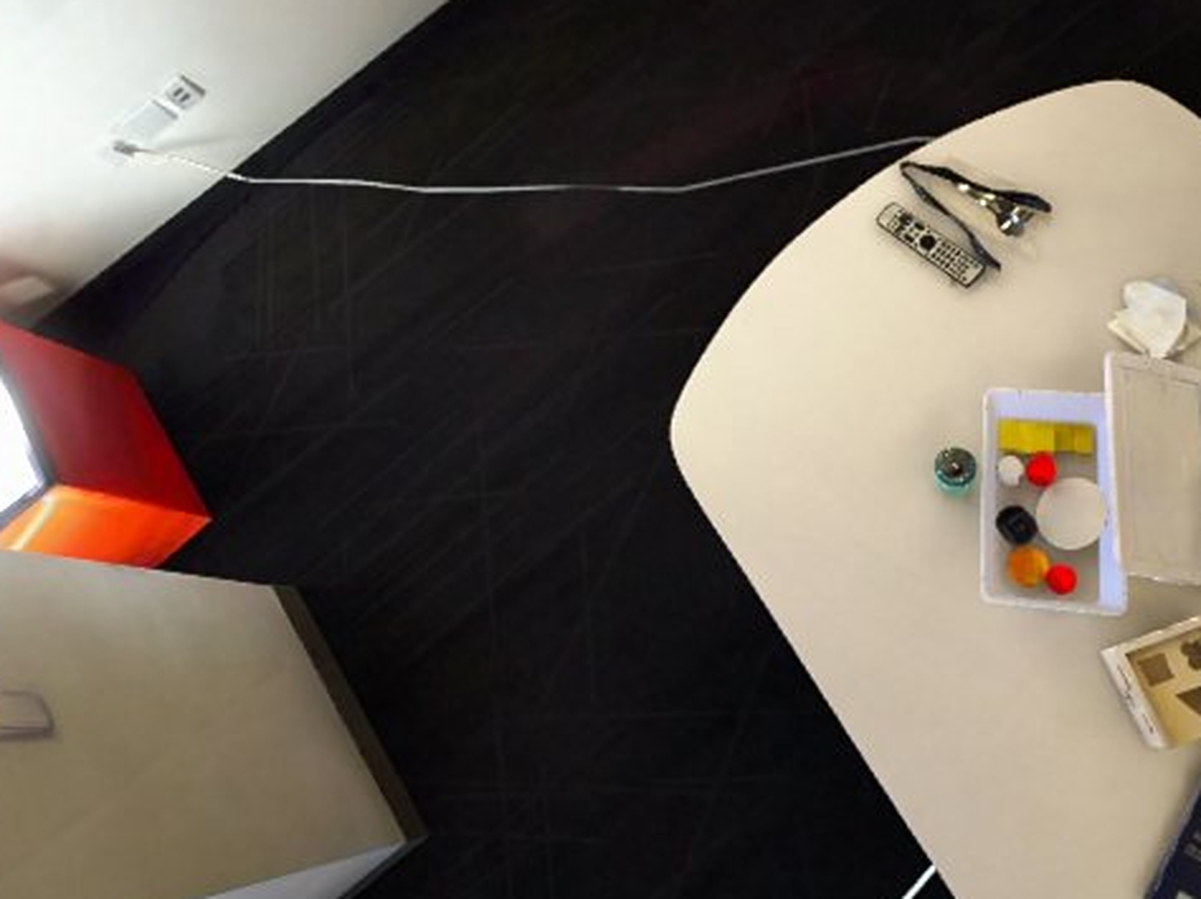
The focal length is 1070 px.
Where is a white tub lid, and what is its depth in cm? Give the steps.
Position in the image: (1143, 429)
Endpoints: (1156, 357), (1169, 582)
Size in pixels = √((1169 − 1156)² + (582 − 357)²) = 225 px
Real size ≈ 34.0 cm
Distance = focal length × real size ÷ size in pixels = 1070 × 34.0 ÷ 225 = 161.7 cm
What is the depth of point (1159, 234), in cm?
179.4
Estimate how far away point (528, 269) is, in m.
2.976
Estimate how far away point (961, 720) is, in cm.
164.7
